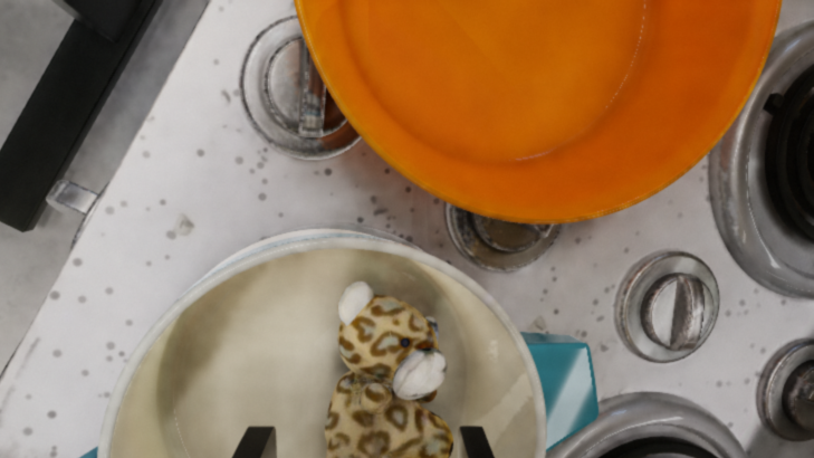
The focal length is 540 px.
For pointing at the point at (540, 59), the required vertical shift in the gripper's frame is up.
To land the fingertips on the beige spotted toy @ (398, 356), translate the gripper 0 inches right, 1 inch up and 1 inch forward.
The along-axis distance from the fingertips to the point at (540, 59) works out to 3 inches.
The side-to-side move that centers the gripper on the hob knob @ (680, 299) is 5 inches right.
